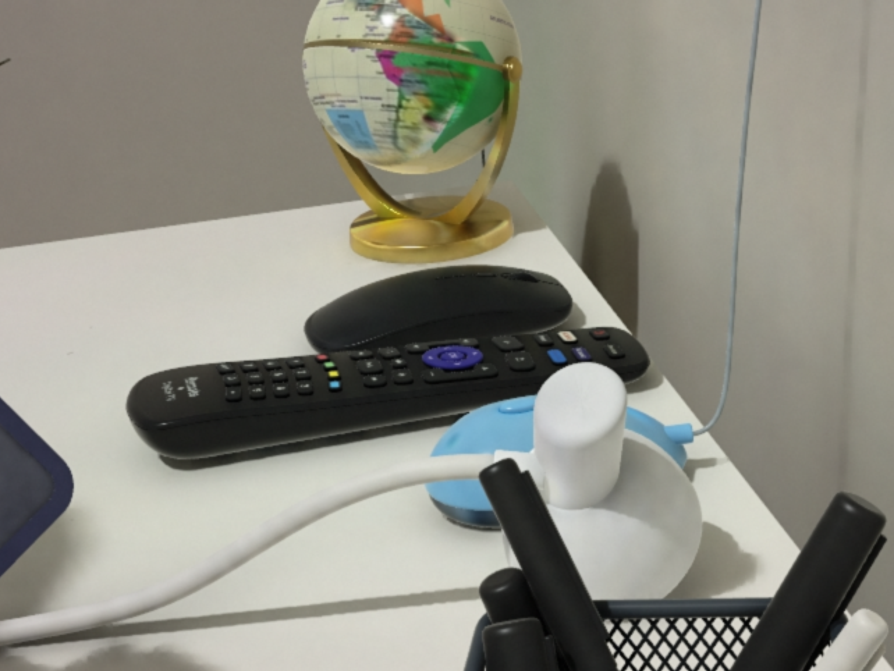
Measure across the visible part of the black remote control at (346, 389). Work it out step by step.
Actual size ~ 19.6 cm
Endpoints: (129, 421), (644, 347)
Apparent size = sqrt((644 - 129)**2 + (421 - 347)**2) = 520 px
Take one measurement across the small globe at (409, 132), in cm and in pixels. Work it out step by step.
Actual size ~ 8.7 cm
Endpoints: (324, 132), (513, 132)
Apparent size = 513 - 324 = 189 px
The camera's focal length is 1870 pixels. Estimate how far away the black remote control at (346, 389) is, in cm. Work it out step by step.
Distance = focal length * actual size / apparent size = 1870 * 19.6 / 520 = 70.5 cm
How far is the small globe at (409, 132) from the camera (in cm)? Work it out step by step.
Distance = focal length * actual size / apparent size = 1870 * 8.7 / 189 = 86.1 cm
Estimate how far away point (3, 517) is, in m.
0.412
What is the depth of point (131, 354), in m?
0.792
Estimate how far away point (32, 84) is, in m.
2.028
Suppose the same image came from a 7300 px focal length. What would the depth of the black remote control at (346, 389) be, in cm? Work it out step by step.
Distance = focal length * actual size / apparent size = 7300 * 19.6 / 520 = 275.2 cm
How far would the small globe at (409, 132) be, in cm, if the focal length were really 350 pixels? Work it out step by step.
Distance = focal length * actual size / apparent size = 350 * 8.7 / 189 = 16.1 cm
